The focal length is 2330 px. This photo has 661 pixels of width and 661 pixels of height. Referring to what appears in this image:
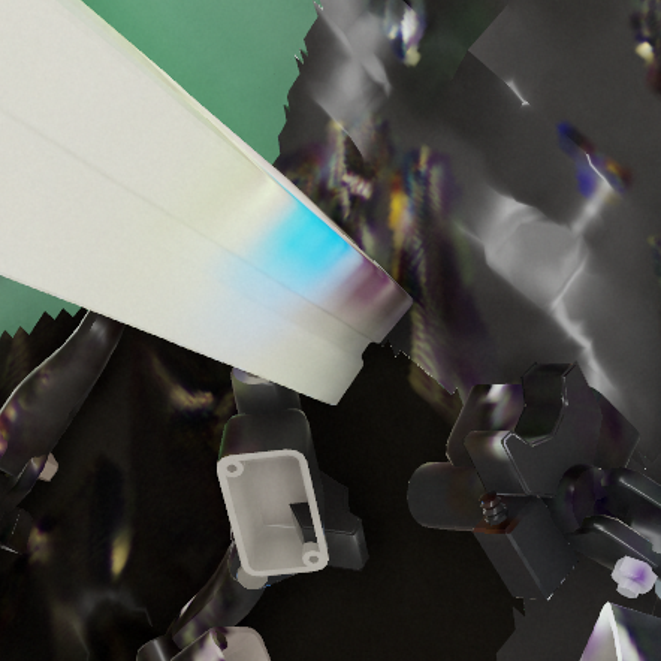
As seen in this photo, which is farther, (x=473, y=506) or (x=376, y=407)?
(x=376, y=407)

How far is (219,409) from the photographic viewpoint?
2.437 feet

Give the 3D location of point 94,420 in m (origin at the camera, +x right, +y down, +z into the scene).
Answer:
(-0.077, 0.029, 0.758)

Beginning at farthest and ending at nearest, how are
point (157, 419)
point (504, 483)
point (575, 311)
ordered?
point (157, 419) → point (575, 311) → point (504, 483)

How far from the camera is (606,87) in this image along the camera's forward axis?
2.152 ft

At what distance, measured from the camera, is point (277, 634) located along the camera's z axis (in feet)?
2.42

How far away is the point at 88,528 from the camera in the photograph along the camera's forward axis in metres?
0.76

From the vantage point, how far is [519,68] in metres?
0.65

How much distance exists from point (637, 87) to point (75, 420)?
221 mm

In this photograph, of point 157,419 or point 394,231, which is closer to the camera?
point 394,231

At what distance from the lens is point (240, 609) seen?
72.7 centimetres

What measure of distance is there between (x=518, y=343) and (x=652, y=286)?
0.04 meters

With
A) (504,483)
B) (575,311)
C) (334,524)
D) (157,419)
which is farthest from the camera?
(157,419)

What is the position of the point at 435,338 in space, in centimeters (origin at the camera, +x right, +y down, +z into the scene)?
(3.0, 0.2, 65.9)

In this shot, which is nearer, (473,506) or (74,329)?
(473,506)

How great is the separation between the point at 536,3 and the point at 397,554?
6.61 inches

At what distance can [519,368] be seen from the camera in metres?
0.65

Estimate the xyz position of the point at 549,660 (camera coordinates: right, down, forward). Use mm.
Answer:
(63, 95, 671)

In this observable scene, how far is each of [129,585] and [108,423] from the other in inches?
2.12

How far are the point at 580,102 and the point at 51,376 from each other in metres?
0.20

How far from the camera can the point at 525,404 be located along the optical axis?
60.8 cm

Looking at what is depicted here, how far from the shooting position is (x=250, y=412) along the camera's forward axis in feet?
2.24

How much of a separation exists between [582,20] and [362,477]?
15.0 cm
